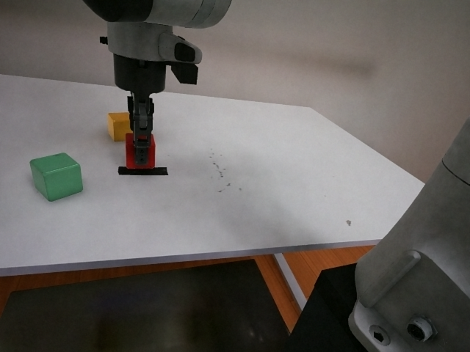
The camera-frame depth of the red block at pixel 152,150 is 46 cm.
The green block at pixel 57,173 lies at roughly 37 cm from the camera.
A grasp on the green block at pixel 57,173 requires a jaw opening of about 7 cm.
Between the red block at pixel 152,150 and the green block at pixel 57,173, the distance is 14 cm.
